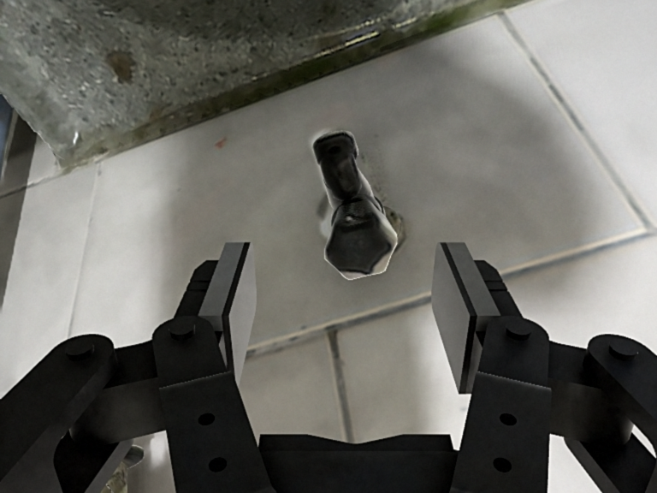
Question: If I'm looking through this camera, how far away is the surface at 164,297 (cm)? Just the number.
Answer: 33.3

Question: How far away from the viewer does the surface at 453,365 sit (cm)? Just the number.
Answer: 13.3

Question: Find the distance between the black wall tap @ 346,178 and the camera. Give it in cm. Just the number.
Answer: 25.6

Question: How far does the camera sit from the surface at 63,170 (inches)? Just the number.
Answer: 17.8

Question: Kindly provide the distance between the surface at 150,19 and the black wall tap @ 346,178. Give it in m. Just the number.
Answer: 0.249

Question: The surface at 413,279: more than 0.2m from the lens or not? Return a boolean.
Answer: true

